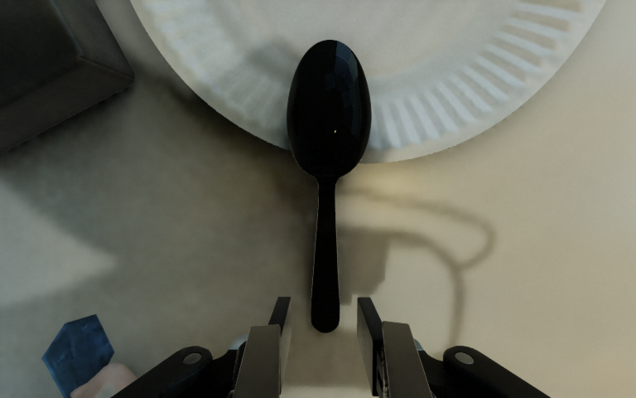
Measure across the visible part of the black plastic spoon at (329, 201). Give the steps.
Physical size ~ 15.8 cm
Endpoints: (329, 39), (329, 332)
Size in pixels = 332 - 39 = 293 px
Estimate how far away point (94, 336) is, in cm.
15.6
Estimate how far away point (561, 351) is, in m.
0.158
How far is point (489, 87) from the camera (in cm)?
11.4
